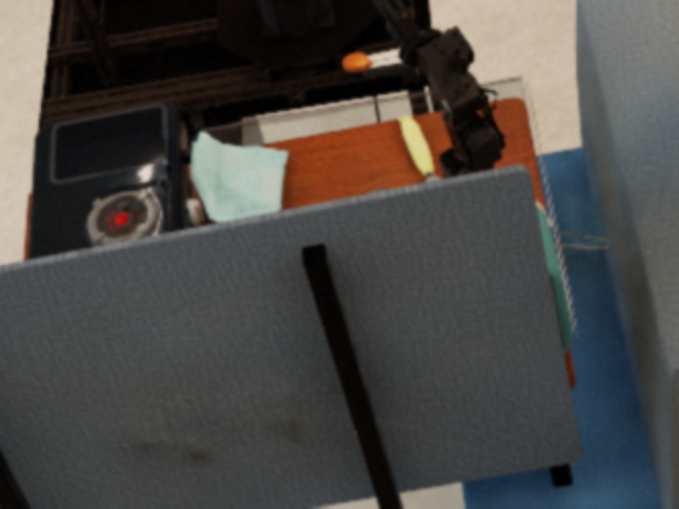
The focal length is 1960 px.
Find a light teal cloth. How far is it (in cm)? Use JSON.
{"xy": [232, 175], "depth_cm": 222.8}
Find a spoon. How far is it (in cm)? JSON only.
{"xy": [413, 132], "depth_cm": 219.8}
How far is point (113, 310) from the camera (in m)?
1.813
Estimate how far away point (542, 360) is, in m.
1.889
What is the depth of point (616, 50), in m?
2.133
